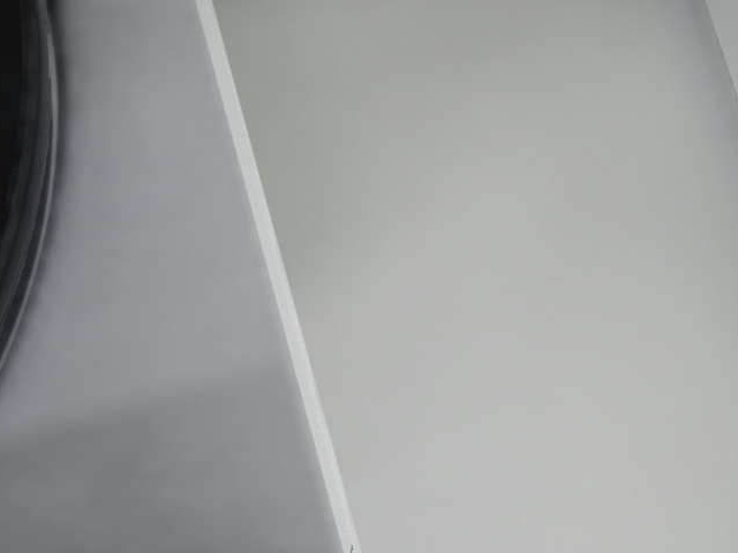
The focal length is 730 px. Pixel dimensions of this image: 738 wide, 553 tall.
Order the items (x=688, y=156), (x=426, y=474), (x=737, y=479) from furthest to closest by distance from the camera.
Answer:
(x=688, y=156) > (x=737, y=479) > (x=426, y=474)

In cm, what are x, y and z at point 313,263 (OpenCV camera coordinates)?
(-7.0, -1.7, 92.0)

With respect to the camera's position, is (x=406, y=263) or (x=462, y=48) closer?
(x=406, y=263)

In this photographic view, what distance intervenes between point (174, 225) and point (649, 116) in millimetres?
933

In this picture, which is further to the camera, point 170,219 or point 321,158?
point 321,158

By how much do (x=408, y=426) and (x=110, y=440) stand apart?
2.201 feet

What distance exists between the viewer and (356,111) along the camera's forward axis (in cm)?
96.7

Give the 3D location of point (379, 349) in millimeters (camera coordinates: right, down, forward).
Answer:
(14, 92, 916)

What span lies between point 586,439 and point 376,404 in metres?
0.28

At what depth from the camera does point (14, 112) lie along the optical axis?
0.25m

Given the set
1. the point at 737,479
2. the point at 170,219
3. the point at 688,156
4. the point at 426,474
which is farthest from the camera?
the point at 688,156

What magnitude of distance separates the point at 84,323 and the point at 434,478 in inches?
27.49

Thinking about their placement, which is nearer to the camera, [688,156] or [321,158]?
[321,158]

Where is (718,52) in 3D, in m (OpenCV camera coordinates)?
(0.499, -0.320, 1.036)

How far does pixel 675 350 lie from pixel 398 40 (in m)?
0.57

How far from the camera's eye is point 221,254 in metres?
0.27

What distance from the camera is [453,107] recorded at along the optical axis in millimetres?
994

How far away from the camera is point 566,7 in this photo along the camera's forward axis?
105.6 cm

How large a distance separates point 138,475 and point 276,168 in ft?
2.31

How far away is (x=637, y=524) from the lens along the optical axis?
937mm

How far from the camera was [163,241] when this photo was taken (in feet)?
0.90

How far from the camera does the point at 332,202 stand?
939 millimetres

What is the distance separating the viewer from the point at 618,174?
3.354 feet
